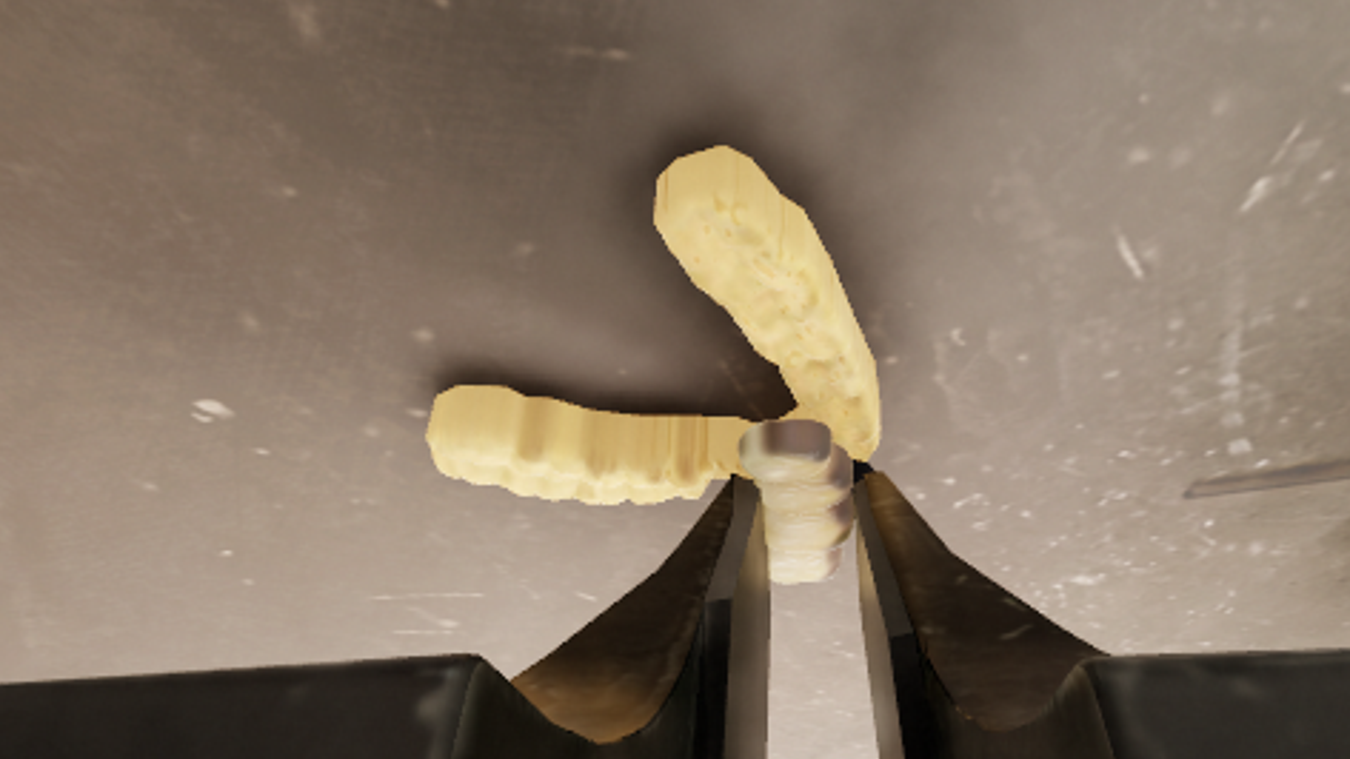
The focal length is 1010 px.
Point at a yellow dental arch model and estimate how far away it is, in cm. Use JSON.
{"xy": [749, 238], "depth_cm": 11.8}
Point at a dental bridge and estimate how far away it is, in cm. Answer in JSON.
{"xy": [817, 503], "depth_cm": 13.9}
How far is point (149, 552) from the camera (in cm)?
19.0
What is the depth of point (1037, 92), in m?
0.119
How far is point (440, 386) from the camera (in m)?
0.156
